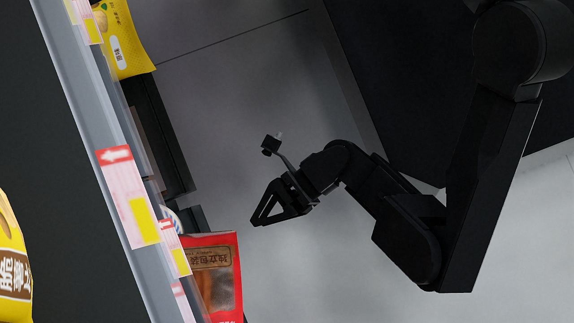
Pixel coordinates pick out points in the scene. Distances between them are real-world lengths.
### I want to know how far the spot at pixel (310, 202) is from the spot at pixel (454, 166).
1.1 ft

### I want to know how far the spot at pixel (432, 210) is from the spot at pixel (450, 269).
0.4 ft

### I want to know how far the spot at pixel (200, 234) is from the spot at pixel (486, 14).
2.3 ft

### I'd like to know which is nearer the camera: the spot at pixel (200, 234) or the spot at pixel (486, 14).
the spot at pixel (486, 14)

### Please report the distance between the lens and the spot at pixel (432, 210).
8.3 ft

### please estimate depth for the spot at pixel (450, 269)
8.0 ft

